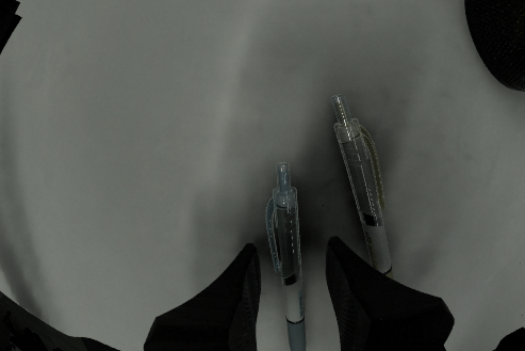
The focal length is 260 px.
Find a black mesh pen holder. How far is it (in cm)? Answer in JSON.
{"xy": [504, 60], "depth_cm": 8.6}
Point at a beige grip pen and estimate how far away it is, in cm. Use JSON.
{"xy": [360, 176], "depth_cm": 11.1}
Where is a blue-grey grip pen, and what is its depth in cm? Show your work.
Location: (295, 303)
Edges: (273, 262), (301, 261)
Apparent size = √((301 - 273)² + (262 - 261)²) = 28 px
True size ≈ 1.5 cm
Distance from the camera = focal length × true size / apparent size = 260 × 1.5 / 28 = 13.9 cm
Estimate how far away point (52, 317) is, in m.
0.163
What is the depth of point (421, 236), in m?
0.137
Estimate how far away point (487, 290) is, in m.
0.161
